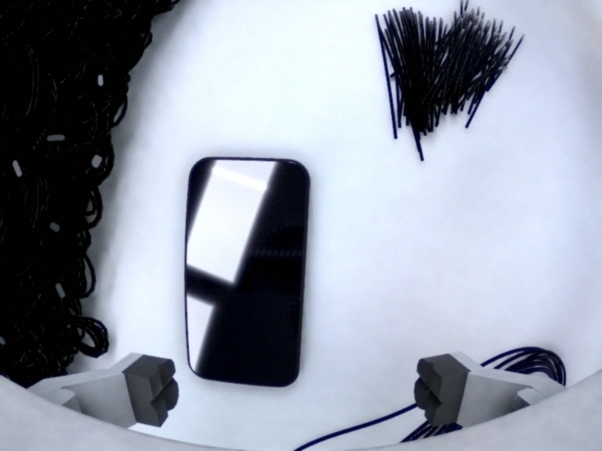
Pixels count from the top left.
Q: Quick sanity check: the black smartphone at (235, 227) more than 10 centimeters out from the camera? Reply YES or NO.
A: YES
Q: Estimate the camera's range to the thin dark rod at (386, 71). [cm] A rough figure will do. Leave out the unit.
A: 17
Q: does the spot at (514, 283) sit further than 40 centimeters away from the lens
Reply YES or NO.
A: NO
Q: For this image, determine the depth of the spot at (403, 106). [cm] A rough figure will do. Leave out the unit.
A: 17
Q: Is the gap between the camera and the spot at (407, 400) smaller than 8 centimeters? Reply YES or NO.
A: NO
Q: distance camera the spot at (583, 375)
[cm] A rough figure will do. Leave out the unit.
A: 18
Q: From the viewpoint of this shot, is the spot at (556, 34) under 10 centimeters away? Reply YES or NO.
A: NO
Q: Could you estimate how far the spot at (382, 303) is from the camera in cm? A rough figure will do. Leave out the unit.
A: 17
